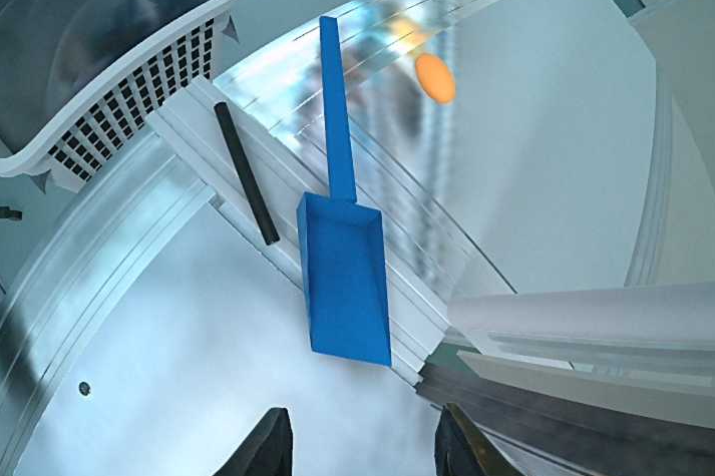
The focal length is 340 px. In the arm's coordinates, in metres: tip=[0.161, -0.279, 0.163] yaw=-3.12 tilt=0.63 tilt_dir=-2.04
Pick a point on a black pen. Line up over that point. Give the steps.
Black pen: pixel (250, 179)
Where the gripper would land: (297, 356)
Offset right in the picture: about -0.033 m
Offset up in the picture: about 0.123 m
Picture right, in the arm's axes = (cos(yaw), sin(yaw)) = (cos(-3.12), sin(-3.12)) = (-1.000, -0.022)
Picture up, in the arm's axes = (-sin(yaw), cos(yaw)) = (0.022, -1.000)
Move = offset right * picture right + offset up * picture up = -0.033 * (-1.000, -0.022) + 0.123 * (0.022, -1.000) = (0.036, -0.122) m
Goal = tip + move = (0.161, -0.279) + (0.036, -0.122) = (0.197, -0.401) m
Distance to move = sqrt(0.036^2 + (-0.122)^2) = 0.127 m
Already lined up (within 0.02 m)? 0.127 >= 0.02, so no
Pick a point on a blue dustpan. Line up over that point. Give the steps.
Blue dustpan: pixel (333, 308)
Where the gripper would land: (297, 356)
Offset right in the picture: about 0.025 m
Offset up in the picture: about 0.033 m
Picture right, in the arm's axes = (cos(yaw), sin(yaw)) = (cos(-3.12), sin(-3.12)) = (-1.000, -0.022)
Picture up, in the arm's axes = (-sin(yaw), cos(yaw)) = (0.022, -1.000)
Move = offset right * picture right + offset up * picture up = 0.025 * (-1.000, -0.022) + 0.033 * (0.022, -1.000) = (-0.024, -0.034) m
Goal = tip + move = (0.161, -0.279) + (-0.024, -0.034) = (0.137, -0.313) m
Distance to move = sqrt((-0.024)^2 + (-0.034)^2) = 0.042 m
Already lined up (within 0.02 m)? 0.042 >= 0.02, so no
